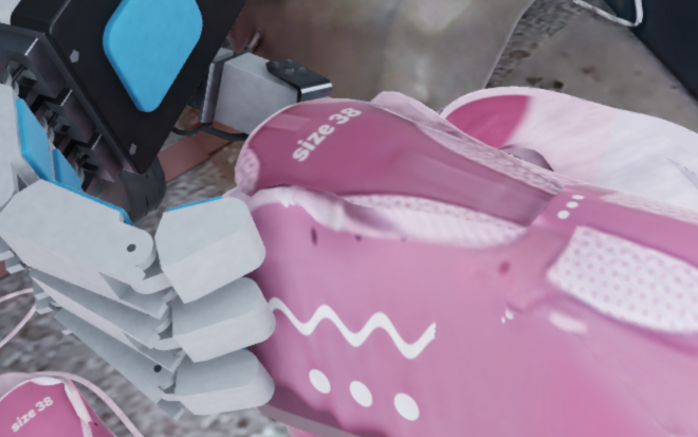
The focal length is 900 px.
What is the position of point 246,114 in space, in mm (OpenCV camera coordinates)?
(-51, -52, 450)

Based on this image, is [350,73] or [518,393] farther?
[350,73]

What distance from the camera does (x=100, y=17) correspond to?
0.350m

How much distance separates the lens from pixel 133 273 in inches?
10.70

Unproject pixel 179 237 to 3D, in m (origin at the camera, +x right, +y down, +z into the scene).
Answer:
(-0.052, 0.006, 0.278)

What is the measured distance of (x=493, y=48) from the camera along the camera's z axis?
0.966 meters

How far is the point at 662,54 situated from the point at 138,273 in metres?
1.086

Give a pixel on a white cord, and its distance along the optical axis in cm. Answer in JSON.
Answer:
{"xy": [638, 12], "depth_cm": 120.8}

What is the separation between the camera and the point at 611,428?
9.95 inches

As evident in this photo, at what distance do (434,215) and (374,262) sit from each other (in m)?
0.025

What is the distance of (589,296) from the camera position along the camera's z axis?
25.6 centimetres

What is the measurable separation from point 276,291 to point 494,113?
1.204 feet

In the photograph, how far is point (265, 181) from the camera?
1.036ft

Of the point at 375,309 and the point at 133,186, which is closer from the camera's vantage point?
the point at 375,309

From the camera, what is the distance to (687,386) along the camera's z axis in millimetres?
241

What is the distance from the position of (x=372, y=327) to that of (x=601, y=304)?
3.11 inches

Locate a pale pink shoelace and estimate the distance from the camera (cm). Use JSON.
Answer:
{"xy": [139, 435], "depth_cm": 82.5}

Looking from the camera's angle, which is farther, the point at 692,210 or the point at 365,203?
the point at 365,203

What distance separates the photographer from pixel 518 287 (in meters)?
0.268
